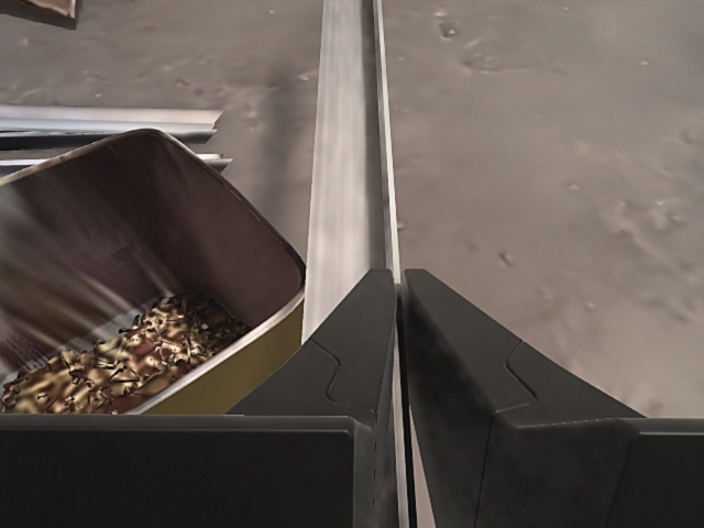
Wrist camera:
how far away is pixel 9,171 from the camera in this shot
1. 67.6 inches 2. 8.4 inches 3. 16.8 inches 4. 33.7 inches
3

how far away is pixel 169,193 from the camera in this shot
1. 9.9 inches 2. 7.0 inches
1

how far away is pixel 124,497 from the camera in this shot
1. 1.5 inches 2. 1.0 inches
1

